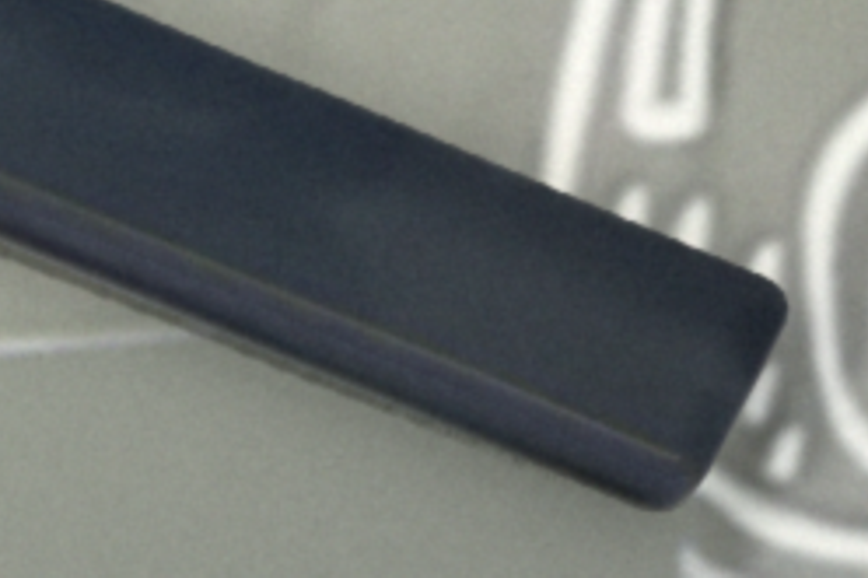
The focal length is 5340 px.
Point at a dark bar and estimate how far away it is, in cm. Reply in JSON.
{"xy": [159, 180], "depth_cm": 74.2}
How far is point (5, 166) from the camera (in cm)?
73.9
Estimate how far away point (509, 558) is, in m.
0.746
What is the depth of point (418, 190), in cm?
74.8
